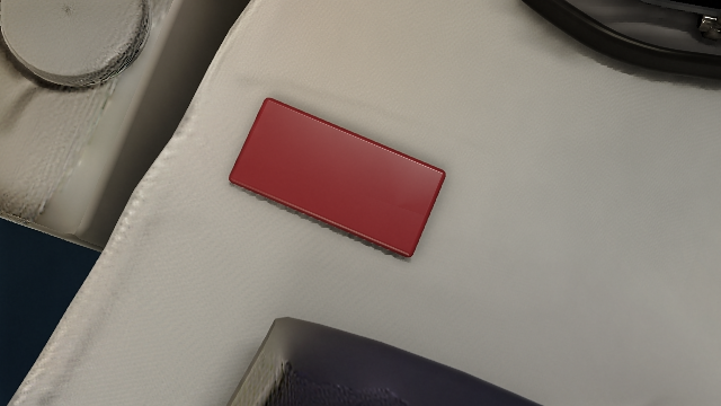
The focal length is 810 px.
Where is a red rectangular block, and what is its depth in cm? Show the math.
Position in the image: (371, 200)
Edge pixels: (246, 138), (429, 215)
Apparent size = √((429 - 246)² + (215 - 138)²) = 199 px
Real size ≈ 14.8 cm
Distance = focal length · real size / apparent size = 810 · 14.8 / 199 = 60.2 cm
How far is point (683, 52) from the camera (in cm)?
60.4
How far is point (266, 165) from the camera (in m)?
0.609
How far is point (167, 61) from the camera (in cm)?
78.9
